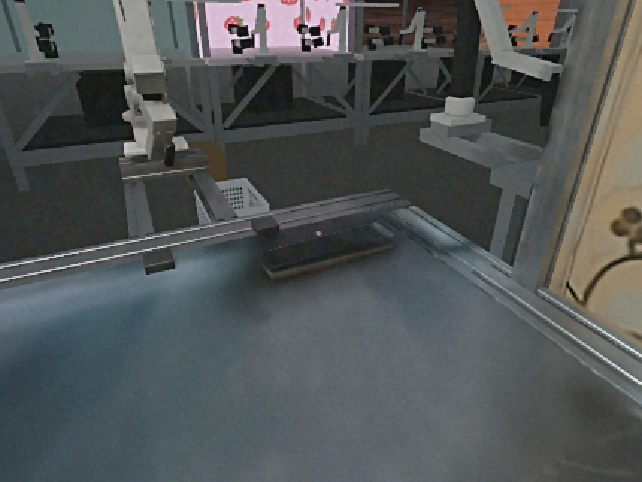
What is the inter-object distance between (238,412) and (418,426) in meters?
0.124

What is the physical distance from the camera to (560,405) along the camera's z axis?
0.290m

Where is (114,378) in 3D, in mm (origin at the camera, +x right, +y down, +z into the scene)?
(-156, 102, 315)

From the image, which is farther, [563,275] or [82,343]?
[563,275]

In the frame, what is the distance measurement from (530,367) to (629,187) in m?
0.166

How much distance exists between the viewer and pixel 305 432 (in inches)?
10.81

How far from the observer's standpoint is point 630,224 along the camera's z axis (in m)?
0.321

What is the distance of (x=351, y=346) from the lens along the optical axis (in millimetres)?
340

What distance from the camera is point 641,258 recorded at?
12.62 inches

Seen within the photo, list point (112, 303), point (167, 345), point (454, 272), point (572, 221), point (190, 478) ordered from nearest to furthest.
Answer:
1. point (190, 478)
2. point (167, 345)
3. point (572, 221)
4. point (112, 303)
5. point (454, 272)

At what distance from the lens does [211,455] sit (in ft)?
0.858

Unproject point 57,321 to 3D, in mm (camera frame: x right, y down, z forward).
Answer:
(-236, 70, 371)

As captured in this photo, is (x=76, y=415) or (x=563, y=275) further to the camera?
(x=563, y=275)

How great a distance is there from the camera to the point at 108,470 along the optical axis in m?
0.254

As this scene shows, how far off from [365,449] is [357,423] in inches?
0.75

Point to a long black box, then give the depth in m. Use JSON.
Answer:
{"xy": [272, 260], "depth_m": 0.419}

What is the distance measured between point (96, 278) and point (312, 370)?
262mm

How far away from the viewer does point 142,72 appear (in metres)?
0.452
